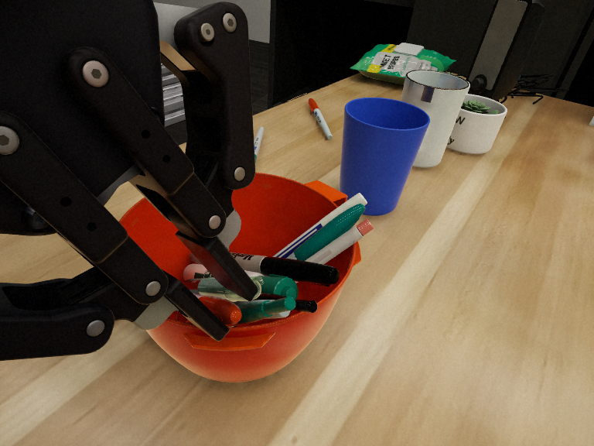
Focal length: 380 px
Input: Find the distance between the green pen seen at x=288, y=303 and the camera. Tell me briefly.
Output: The green pen seen at x=288, y=303 appears at a camera distance of 14.2 cm.
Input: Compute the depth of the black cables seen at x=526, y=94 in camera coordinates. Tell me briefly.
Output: The black cables seen at x=526, y=94 lies at roughly 72.8 cm from the camera.
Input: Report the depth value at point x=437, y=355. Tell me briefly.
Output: Point x=437, y=355 has a depth from the camera of 25.7 cm.
